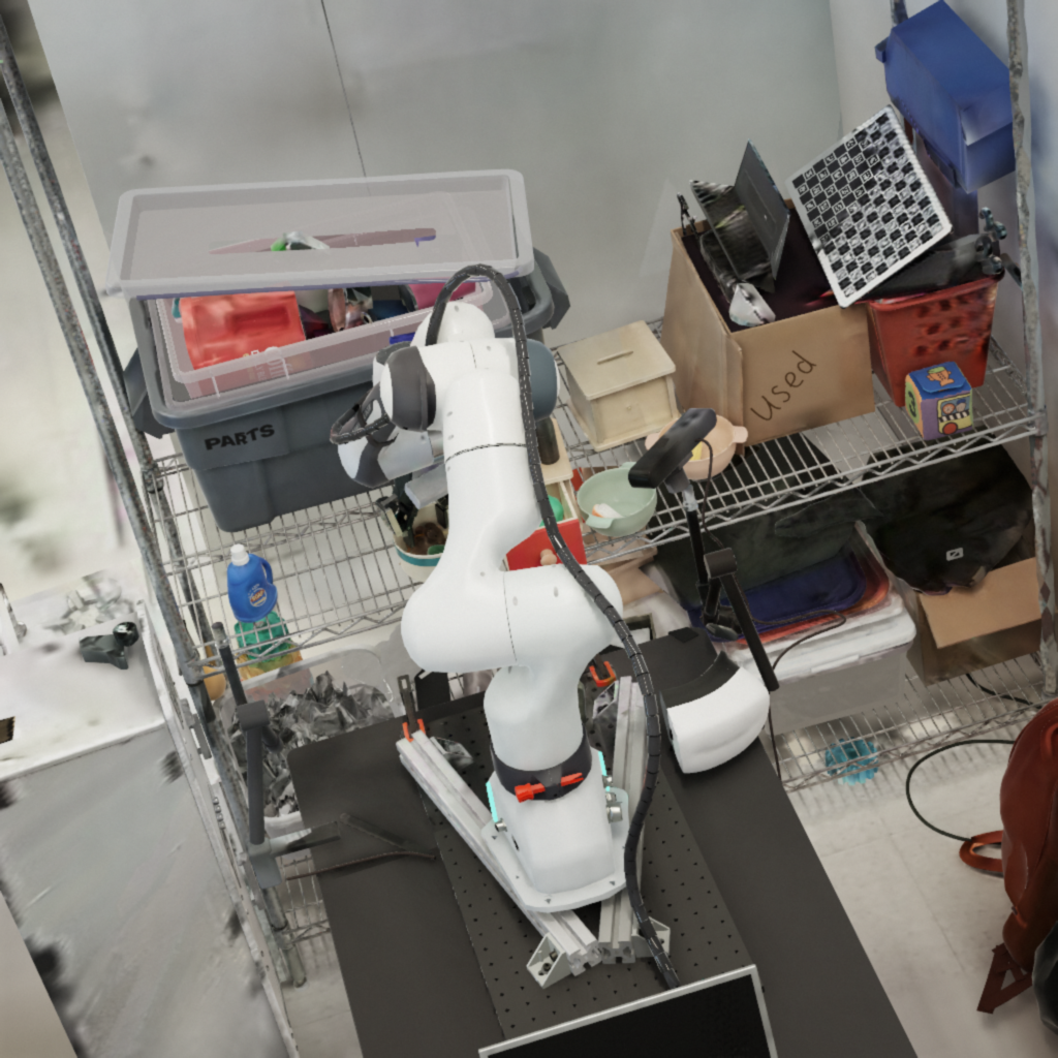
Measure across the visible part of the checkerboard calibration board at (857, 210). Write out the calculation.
Real size: about 20.6 cm
Endpoints: (808, 236), (927, 175)
Apparent size = sqrt((927 - 808)^2 + (236 - 175)^2) = 134 px
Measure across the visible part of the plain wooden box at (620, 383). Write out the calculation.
Real size: about 18.2 cm
Endpoints: (603, 332), (638, 438)
Apparent size = sqrt((638 - 603)^2 + (438 - 332)^2) = 112 px
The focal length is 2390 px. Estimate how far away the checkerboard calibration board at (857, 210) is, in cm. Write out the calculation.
Depth = focal length * real size / apparent size = 2390 * 20.6 / 134 = 367.4 cm
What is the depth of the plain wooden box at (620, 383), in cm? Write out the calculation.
Depth = focal length * real size / apparent size = 2390 * 18.2 / 112 = 388.4 cm
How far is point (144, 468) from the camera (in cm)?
386.0
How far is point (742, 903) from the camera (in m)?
2.91
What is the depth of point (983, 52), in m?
3.49
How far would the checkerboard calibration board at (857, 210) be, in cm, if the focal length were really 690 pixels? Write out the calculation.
Depth = focal length * real size / apparent size = 690 * 20.6 / 134 = 106.1 cm
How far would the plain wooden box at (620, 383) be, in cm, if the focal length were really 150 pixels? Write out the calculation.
Depth = focal length * real size / apparent size = 150 * 18.2 / 112 = 24.4 cm
